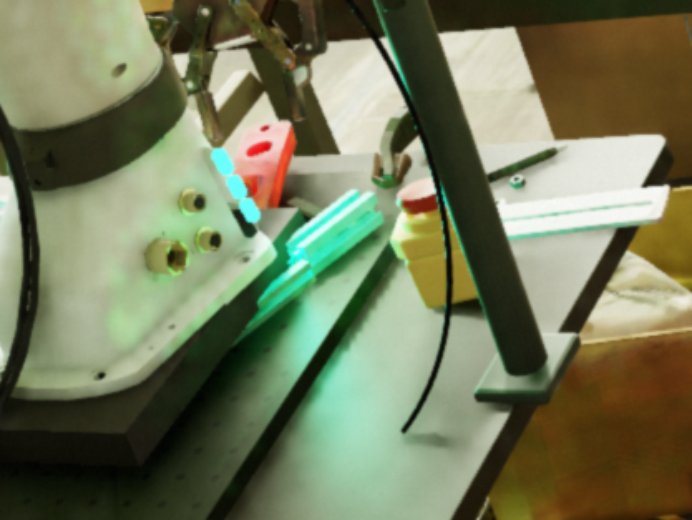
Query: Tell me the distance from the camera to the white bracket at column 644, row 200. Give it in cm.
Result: about 143 cm
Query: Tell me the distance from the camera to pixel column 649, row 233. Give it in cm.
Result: about 251 cm
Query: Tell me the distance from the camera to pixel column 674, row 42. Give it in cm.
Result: about 282 cm
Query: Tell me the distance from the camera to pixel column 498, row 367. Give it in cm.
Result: about 132 cm
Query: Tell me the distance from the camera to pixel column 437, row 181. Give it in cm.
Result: about 122 cm
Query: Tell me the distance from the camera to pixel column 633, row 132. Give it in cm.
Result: about 293 cm
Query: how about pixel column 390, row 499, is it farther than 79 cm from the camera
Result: yes
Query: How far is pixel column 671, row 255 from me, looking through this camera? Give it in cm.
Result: about 252 cm
